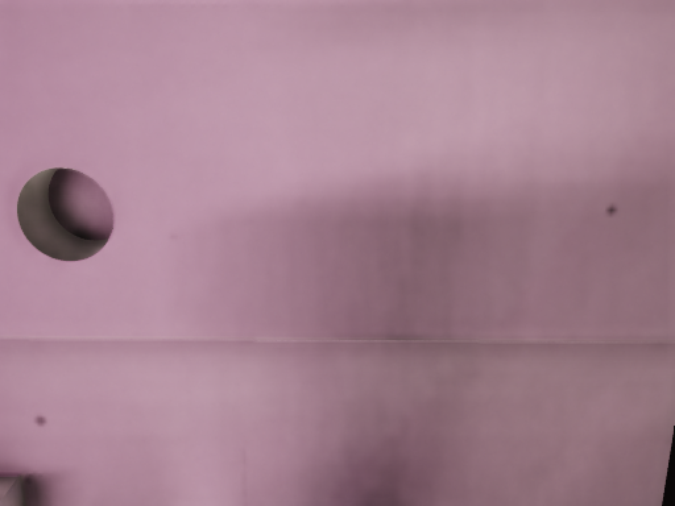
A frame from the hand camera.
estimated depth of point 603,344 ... 147 mm
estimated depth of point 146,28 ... 116 mm
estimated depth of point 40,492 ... 157 mm
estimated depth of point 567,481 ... 156 mm
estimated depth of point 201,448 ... 154 mm
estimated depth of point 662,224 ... 125 mm
